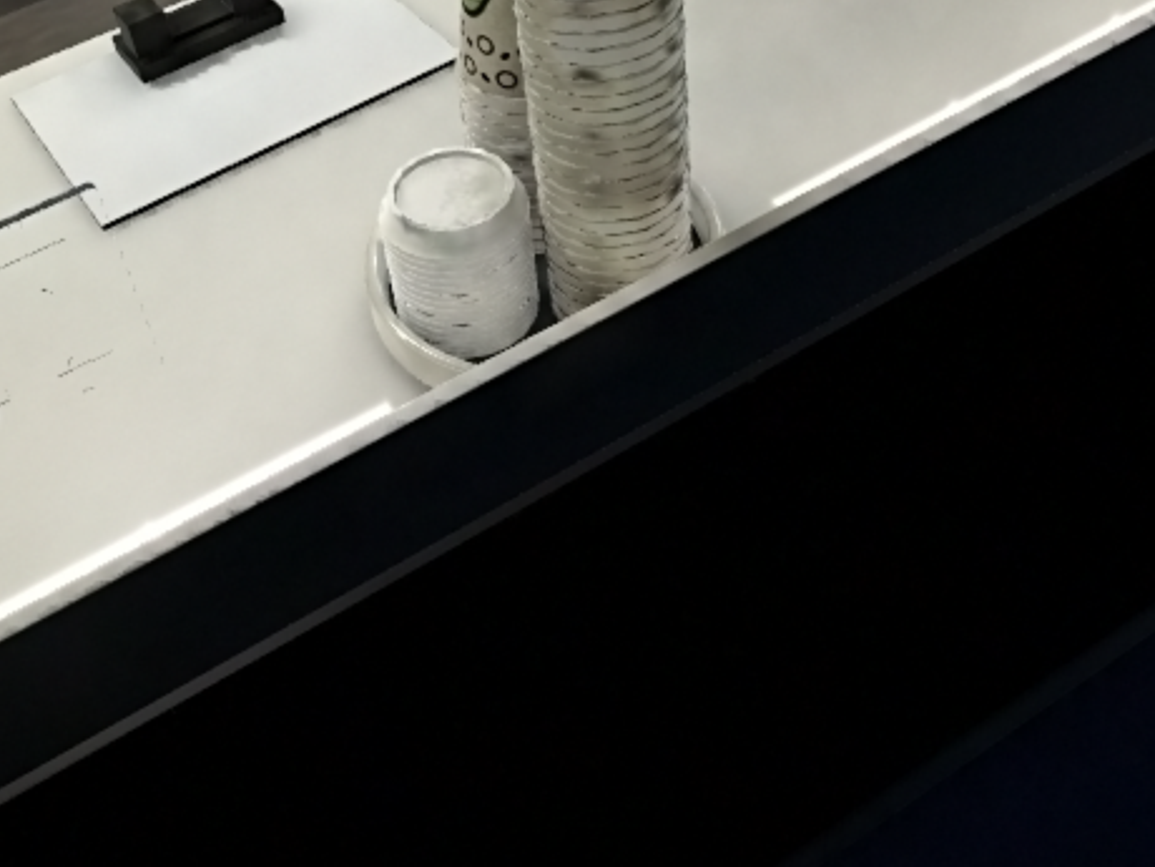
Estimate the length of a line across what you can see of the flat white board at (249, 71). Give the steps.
True size ≈ 30.7 cm
Edge pixels: (57, 163), (399, 1)
Size in pixels = sqrt((399 - 57)^2 + (163 - 1)^2) = 378 px
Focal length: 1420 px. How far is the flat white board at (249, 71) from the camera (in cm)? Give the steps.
Distance = focal length * true size / size in pixels = 1420 * 30.7 / 378 = 115.3 cm
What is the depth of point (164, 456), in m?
0.852
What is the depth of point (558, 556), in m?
0.863
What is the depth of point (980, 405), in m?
1.043
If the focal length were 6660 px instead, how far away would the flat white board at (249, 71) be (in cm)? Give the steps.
Distance = focal length * true size / size in pixels = 6660 * 30.7 / 378 = 540.9 cm
